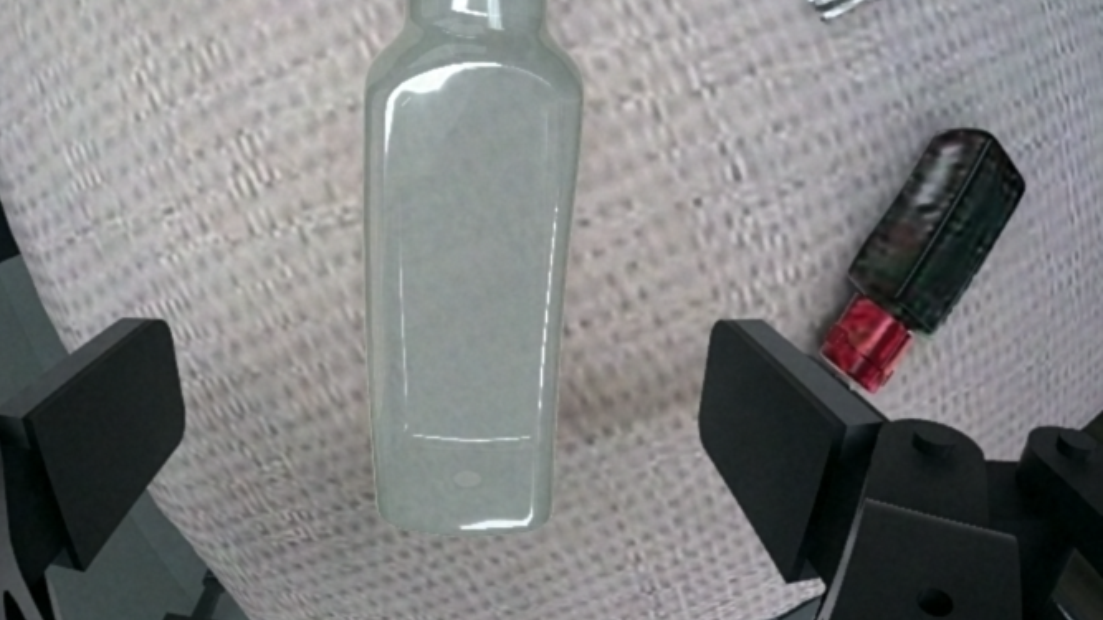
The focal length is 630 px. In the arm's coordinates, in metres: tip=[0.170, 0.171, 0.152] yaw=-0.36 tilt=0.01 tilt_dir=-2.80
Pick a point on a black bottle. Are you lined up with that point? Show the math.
Black bottle: at (921, 227)
Going straight down, the gripper lands at: (450, 270)
Gap right in the picture: about 0.168 m
Gap up in the picture: about 0.007 m
Picture right, in the arm's axes = (cos(yaw), sin(yaw)) = (cos(-0.36), sin(-0.36)) = (0.936, -0.352)
Picture up, in the arm's axes = (-sin(yaw), cos(yaw)) = (0.352, 0.936)
Move = gap right * picture right + gap up * picture up = 0.168 * (0.936, -0.352) + 0.007 * (0.352, 0.936) = (0.160, -0.053) m
Target = tip + move = (0.170, 0.171) + (0.160, -0.053) = (0.330, 0.118) m
Distance to move = sqrt(0.160^2 + (-0.053)^2) = 0.169 m
Lined up (within 0.02 m)? 0.169 >= 0.02, so no
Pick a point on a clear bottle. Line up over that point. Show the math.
Clear bottle: at (467, 400)
Going straight down, the gripper lands at: (450, 270)
Gap right in the picture: about 0.005 m
Gap up in the picture: about -0.037 m
Picture right, in the arm's axes = (cos(yaw), sin(yaw)) = (cos(-0.36), sin(-0.36)) = (0.936, -0.352)
Picture up, in the arm's axes = (-sin(yaw), cos(yaw)) = (0.352, 0.936)
Move = gap right * picture right + gap up * picture up = 0.005 * (0.936, -0.352) + (-0.037) * (0.352, 0.936) = (-0.008, -0.036) m
Target = tip + move = (0.170, 0.171) + (-0.008, -0.036) = (0.162, 0.135) m
Distance to move = sqrt((-0.008)^2 + (-0.036)^2) = 0.037 m
Lined up before the move (within 0.02 m)? 0.037 >= 0.02, so no
